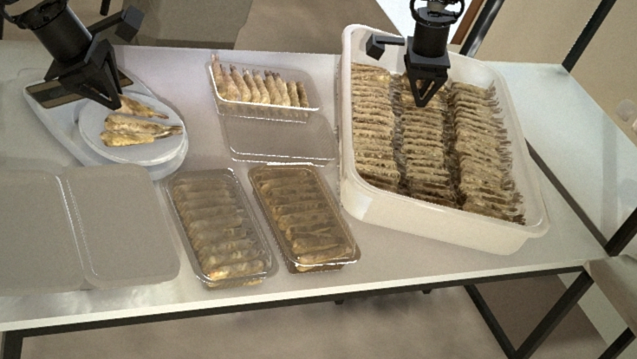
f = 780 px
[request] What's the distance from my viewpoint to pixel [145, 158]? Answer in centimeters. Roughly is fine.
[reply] 104 centimeters
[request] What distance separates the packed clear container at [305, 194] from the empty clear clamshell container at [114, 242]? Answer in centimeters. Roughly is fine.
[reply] 27 centimeters
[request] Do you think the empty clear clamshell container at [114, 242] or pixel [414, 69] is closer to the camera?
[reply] the empty clear clamshell container at [114, 242]
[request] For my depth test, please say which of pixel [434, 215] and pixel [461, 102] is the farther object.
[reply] pixel [461, 102]
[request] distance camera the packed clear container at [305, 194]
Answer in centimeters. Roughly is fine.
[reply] 106 centimeters
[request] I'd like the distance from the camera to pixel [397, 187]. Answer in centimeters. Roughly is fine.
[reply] 123 centimeters
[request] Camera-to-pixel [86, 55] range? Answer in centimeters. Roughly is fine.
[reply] 98 centimeters
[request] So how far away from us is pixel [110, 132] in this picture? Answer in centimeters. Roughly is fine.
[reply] 104 centimeters
